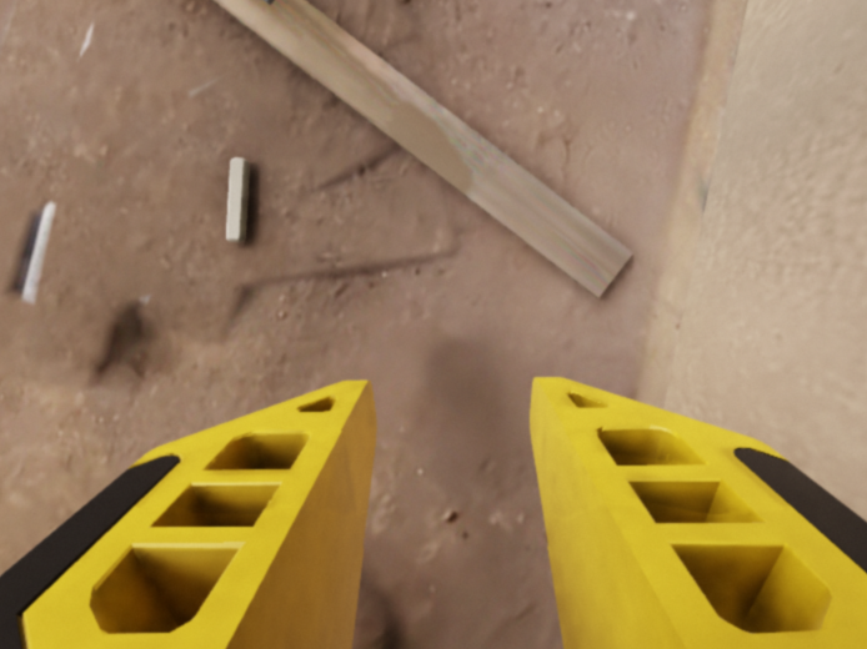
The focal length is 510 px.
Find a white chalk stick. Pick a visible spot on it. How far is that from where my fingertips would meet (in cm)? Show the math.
Where the fingertips would meet: at (452, 402), depth ≈ 9.8 cm
White chalk stick: at (234, 221), depth ≈ 21.0 cm
Forward = object depth − fingertip depth = 21.0 − 9.8 = 11.2 cm
Right of the fingertips ≈ -8.7 cm
Down from the fingertips ≈ -4.4 cm
Straight-line distance = √(forward² + right² + down²) = √(11.2² + (-8.7)² + (-4.4)²) = 14.8 cm
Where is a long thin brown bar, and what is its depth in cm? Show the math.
Position in the image: (321, 36)
Edges: (303, 72), (339, 26)
Size in pixels = √((339 − 303)² + (72 − 26)²) = 58 px
Actual size ≈ 2.4 cm
Depth = focal length × actual size ÷ size in pixels = 510 × 2.4 ÷ 58 = 21.1 cm
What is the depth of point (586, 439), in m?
0.069
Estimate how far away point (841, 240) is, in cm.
13.8
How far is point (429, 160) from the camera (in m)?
0.212
